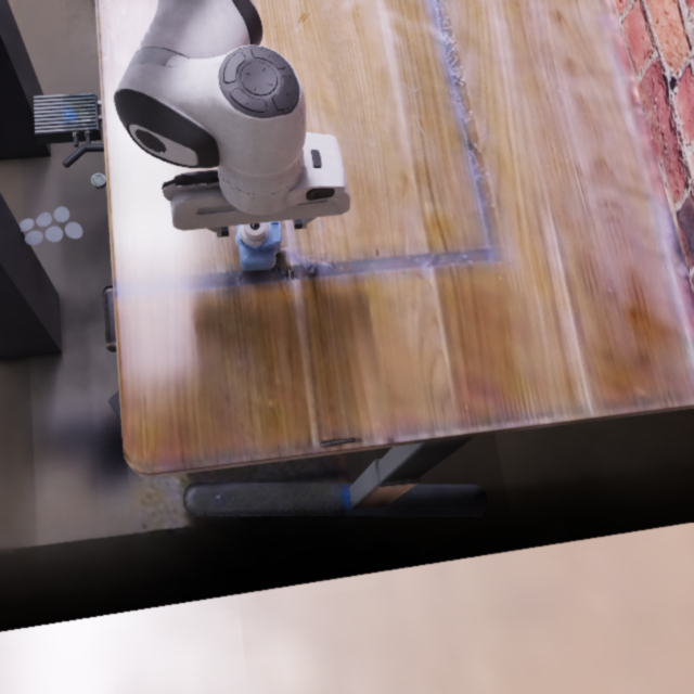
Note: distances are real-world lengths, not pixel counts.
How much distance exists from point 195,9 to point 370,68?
42.7 centimetres

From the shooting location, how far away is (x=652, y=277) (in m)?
1.094

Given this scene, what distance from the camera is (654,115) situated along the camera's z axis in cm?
116.1

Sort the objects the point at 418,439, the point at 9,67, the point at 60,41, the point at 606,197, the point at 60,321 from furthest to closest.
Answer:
the point at 60,41, the point at 60,321, the point at 9,67, the point at 606,197, the point at 418,439

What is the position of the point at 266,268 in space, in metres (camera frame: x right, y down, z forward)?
(-0.101, -0.098, 1.021)

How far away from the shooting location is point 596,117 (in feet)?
3.808

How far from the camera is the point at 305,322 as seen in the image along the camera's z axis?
1.013 m

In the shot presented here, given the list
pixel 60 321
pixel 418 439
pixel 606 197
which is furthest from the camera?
pixel 60 321

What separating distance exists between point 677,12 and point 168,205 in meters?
0.709

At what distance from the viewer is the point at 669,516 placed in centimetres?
190.3

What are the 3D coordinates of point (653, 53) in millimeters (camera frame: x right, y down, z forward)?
(425, -407, 1137)

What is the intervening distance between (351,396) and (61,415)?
103.0 cm

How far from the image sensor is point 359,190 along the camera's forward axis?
3.538ft

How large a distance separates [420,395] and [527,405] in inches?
5.34

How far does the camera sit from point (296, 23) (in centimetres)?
114.6

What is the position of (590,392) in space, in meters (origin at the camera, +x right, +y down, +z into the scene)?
(0.307, 0.057, 1.033)

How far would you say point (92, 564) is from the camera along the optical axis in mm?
1715

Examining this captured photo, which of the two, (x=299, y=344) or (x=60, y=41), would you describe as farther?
(x=60, y=41)

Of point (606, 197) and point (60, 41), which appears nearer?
point (606, 197)

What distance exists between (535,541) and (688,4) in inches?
46.55

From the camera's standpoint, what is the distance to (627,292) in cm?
108.2

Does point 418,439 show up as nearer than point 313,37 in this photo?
Yes

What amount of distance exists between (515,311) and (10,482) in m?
1.207
